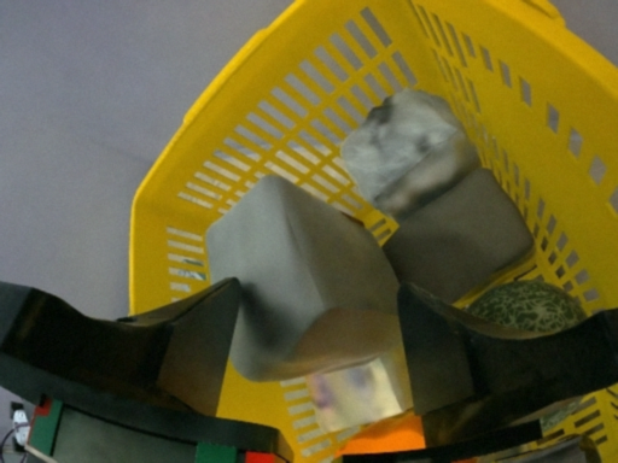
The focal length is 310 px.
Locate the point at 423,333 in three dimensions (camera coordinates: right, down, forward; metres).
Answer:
(0.044, 0.039, 0.111)

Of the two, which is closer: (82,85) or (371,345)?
(371,345)

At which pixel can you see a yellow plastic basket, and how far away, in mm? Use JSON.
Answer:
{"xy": [530, 40], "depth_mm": 81}

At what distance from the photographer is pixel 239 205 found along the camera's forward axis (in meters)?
0.175

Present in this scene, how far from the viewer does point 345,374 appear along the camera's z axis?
0.259 metres

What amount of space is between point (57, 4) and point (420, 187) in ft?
1.468

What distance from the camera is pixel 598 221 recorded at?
0.340 feet

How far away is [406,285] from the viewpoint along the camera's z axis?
0.138 meters

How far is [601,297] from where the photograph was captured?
0.421ft

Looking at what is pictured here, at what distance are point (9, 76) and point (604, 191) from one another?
2.738ft

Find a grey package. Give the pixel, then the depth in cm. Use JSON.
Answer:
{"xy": [280, 265], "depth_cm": 14.3}

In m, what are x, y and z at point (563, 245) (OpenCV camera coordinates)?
(0.246, 0.013, 0.234)

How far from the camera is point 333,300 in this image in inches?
5.17

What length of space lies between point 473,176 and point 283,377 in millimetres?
191

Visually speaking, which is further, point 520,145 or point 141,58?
point 141,58

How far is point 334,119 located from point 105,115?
496 mm

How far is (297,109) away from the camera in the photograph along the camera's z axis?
426 millimetres

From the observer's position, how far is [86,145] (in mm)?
754

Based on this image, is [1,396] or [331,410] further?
[1,396]
